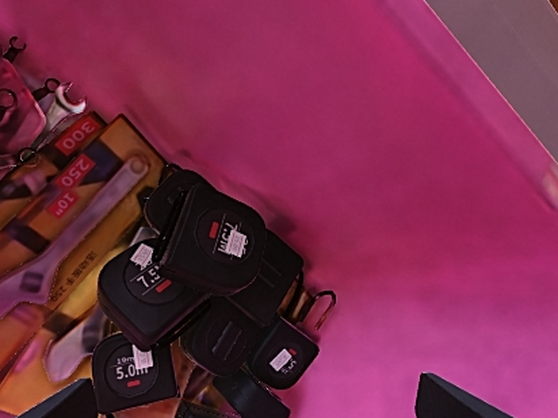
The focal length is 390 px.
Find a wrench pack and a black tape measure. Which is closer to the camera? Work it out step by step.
Wrench pack: pixel (86, 187), depth ≈ 36.5 cm
Black tape measure: pixel (278, 346), depth ≈ 40.4 cm
Depths: 36.5 < 40.4
Answer: wrench pack
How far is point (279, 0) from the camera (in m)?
0.176
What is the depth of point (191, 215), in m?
0.327
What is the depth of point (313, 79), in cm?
20.4
